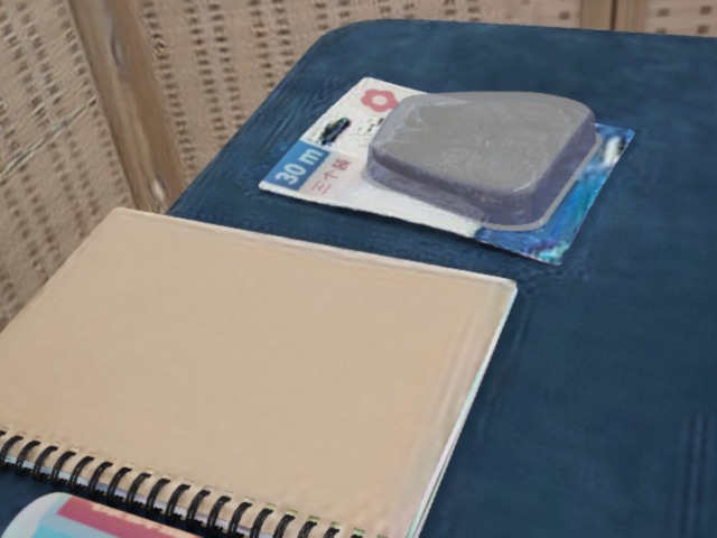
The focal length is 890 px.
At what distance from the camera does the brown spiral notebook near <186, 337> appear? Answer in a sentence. The brown spiral notebook near <186, 337> sits about 38.5 centimeters away.
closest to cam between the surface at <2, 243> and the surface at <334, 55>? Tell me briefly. The surface at <334, 55>, I think.
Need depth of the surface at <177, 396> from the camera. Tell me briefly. Estimated at 36.0 centimeters.
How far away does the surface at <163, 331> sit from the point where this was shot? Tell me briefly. 39.0 centimeters.
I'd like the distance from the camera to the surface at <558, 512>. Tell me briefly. 31.1 centimeters from the camera.
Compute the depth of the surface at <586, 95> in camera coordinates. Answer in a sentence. The camera is 52.9 centimeters from the surface at <586, 95>.
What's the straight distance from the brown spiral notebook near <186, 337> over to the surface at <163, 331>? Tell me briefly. Approximately 1.2 centimeters.
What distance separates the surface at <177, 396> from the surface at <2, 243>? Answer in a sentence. It comes to 52.1 centimeters.
